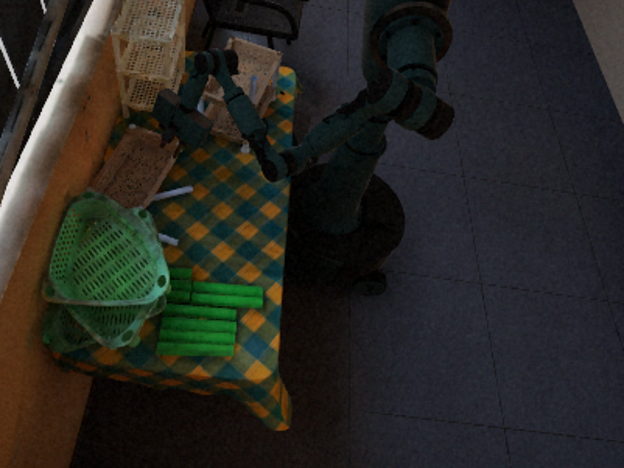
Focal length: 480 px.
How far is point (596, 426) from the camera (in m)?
1.87
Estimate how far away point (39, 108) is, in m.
1.09
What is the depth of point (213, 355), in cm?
115.9
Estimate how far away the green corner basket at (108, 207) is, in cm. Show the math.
Actual size ≈ 25.7 cm
Opposite edges: (51, 248), (161, 248)
Size in pixels = 161 - 51 = 110 px
Depth = focal length * actual size / size in pixels = 480 * 25.7 / 110 = 112.1 cm
